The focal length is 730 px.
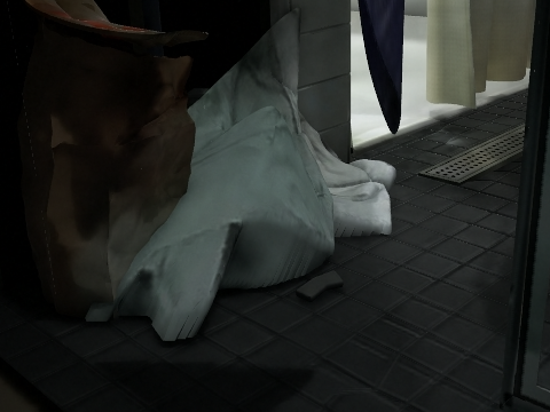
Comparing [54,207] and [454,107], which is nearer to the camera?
[54,207]

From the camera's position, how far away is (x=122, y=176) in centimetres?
72.0

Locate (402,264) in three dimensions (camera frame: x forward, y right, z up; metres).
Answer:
(0.848, 0.147, -0.068)

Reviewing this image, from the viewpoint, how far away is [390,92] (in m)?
0.577

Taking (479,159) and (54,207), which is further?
(479,159)

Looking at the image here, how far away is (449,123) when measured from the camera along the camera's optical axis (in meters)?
1.354

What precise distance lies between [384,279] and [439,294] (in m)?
0.063

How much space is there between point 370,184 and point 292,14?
251 millimetres

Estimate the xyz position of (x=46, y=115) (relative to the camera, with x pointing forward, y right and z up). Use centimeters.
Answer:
(71.9, -22.6, 9.0)

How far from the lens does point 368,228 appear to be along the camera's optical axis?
0.915 meters

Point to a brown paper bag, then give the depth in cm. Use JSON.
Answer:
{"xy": [79, 144], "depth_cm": 70.3}

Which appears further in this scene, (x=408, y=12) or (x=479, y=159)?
(x=408, y=12)

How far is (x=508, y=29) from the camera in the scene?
146.6 cm

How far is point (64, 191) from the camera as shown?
71.5cm

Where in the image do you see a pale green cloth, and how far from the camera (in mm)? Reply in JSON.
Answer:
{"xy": [258, 201], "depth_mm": 782}

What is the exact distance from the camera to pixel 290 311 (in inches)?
29.79

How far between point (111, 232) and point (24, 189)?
0.130 meters

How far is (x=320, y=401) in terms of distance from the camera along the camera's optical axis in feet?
2.043

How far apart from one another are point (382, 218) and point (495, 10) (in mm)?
734
